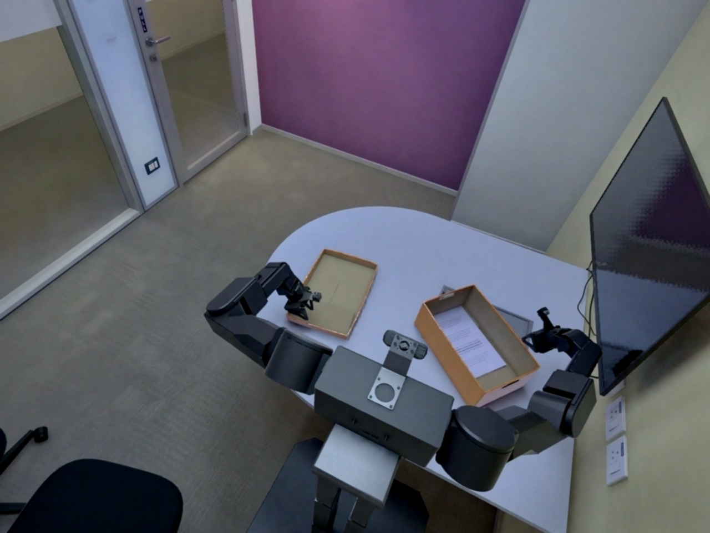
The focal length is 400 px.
Q: Is the socket plate at (618, 412) nearer than 0.9 metres to the camera or not? Write 1 for yes and 0 for no.
A: 0
Q: Tell me the distance between the spot at pixel (501, 122) and the spot at pixel (531, 106).
A: ~0.19 metres
Q: in the picture how much farther away the spot at pixel (281, 421) is than the spot at pixel (263, 522)
A: ~0.52 metres
Q: Could you estimate how far the orange box at (510, 372) is from the camera?
A: ~1.48 metres
